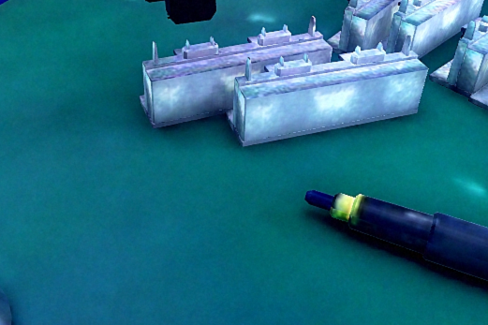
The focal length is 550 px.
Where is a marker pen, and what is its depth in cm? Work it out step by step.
Location: (480, 245)
Endpoints: (450, 267), (466, 221)
Apparent size = √((466 − 450)² + (267 − 221)²) = 49 px
Actual size ≈ 1.6 cm
Depth = focal length × actual size / apparent size = 550 × 1.6 / 49 = 18.0 cm
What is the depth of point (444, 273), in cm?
18.5
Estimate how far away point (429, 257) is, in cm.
18.2
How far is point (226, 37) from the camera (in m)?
0.32
